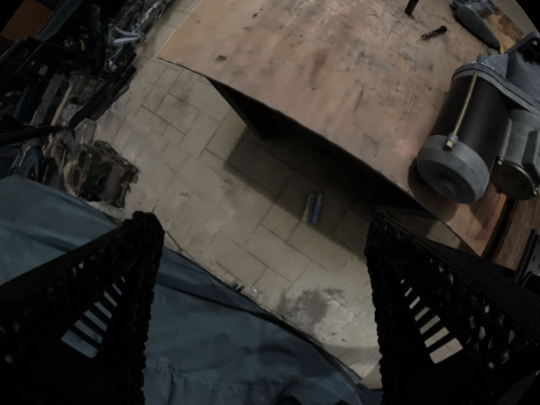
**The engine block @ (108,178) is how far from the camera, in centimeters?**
about 78.4 cm

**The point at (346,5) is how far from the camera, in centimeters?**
about 23.6 cm

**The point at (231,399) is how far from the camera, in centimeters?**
about 37.6 cm

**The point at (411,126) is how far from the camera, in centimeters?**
about 23.1 cm

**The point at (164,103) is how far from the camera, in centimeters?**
about 81.1 cm

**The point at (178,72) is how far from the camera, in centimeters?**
about 79.9 cm

